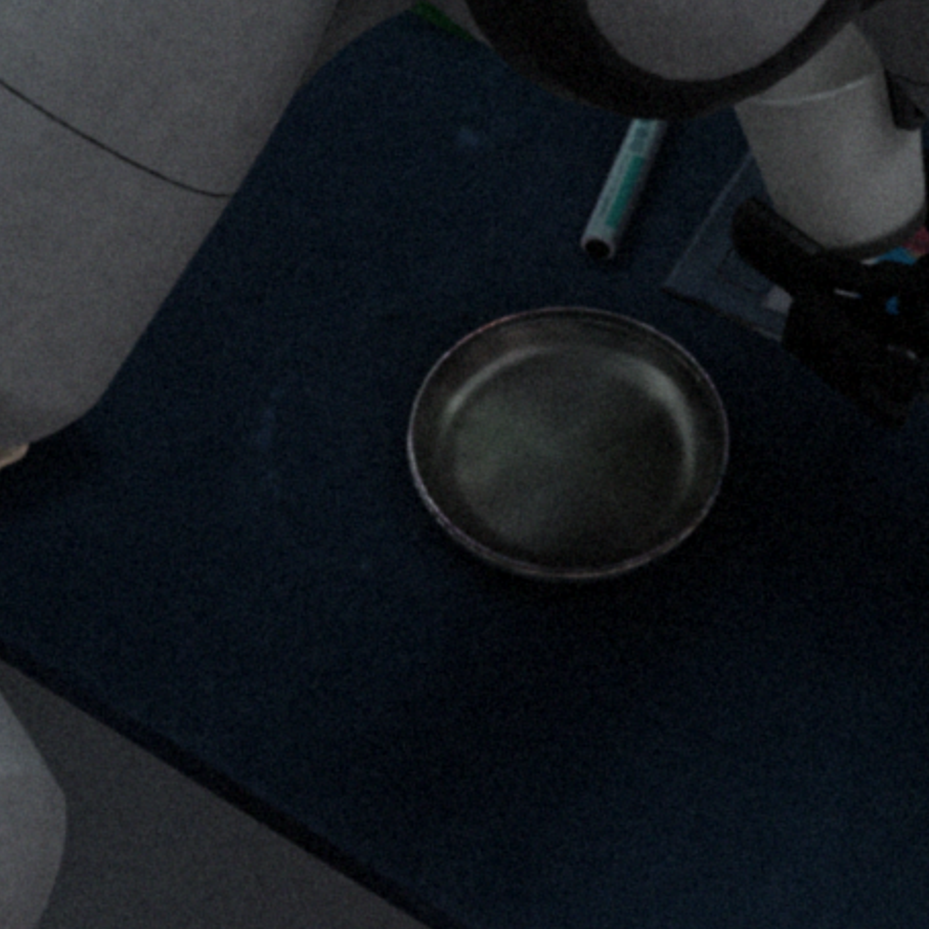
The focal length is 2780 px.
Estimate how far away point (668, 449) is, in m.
1.196
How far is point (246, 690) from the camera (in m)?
1.154
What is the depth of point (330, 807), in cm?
112.3
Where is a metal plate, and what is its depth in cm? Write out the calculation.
Position in the image: (594, 428)
Edges: (409, 440), (727, 440)
Size in the image = 727 - 409 = 318 px
Real size ≈ 13.6 cm
Distance from the camera = focal length * real size / size in the image = 2780 * 13.6 / 318 = 118.9 cm
